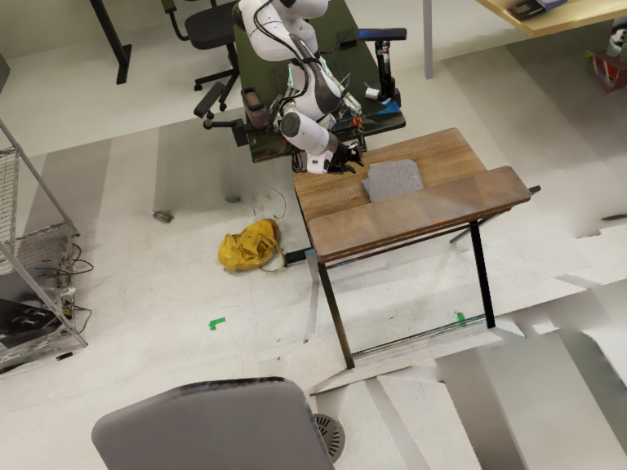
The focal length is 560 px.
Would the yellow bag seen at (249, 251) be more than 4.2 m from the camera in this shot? Nope
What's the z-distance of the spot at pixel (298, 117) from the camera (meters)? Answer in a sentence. The z-distance from the camera to the spot at pixel (298, 117) is 1.53 m.
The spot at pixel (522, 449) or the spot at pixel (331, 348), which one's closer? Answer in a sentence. Of the two, the spot at pixel (331, 348) and the spot at pixel (522, 449), the one nearest the camera is the spot at pixel (522, 449).
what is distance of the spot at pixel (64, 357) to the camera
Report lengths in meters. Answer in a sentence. The spot at pixel (64, 357) appears at a camera distance of 2.50 m.
